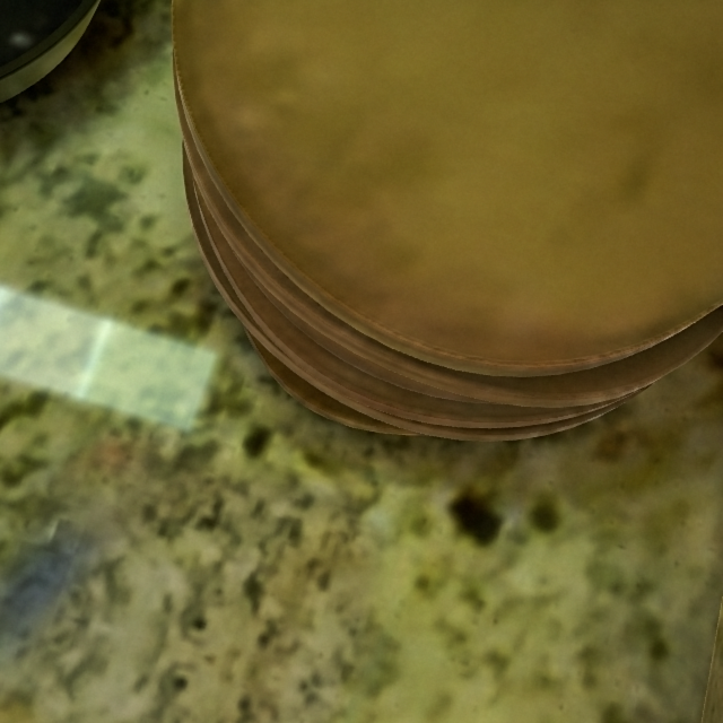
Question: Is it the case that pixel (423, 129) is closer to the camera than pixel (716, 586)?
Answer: yes

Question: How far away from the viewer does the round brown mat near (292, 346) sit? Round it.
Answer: ~9 inches

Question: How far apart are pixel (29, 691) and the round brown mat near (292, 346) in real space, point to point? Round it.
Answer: ~5 inches

